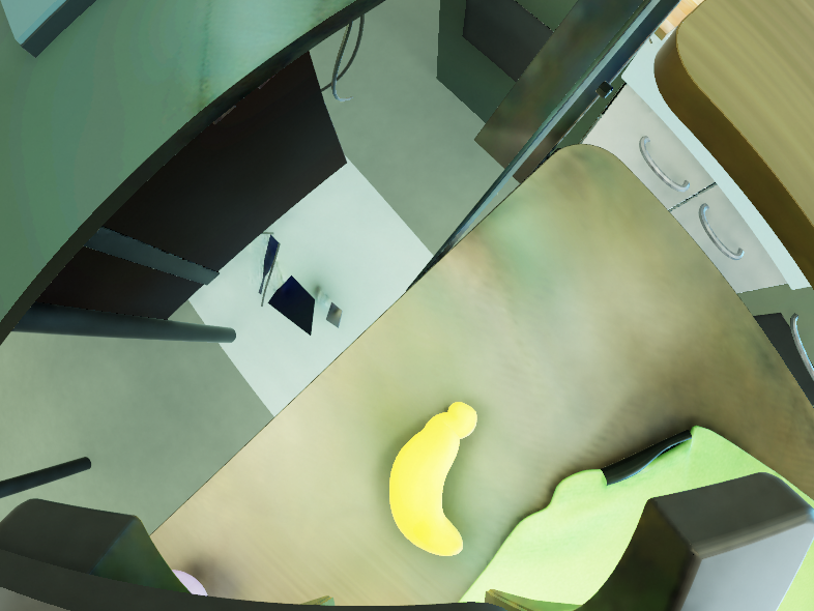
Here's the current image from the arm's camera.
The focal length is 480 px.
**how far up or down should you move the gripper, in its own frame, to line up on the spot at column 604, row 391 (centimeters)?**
up 4

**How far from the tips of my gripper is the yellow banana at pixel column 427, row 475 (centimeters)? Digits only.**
6

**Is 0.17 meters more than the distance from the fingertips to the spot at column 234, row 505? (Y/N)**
Y

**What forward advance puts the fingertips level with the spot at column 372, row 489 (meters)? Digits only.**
0.07

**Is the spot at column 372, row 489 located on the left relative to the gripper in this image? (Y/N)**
Y

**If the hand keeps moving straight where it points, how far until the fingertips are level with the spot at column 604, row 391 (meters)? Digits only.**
0.08

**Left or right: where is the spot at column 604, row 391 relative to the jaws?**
right

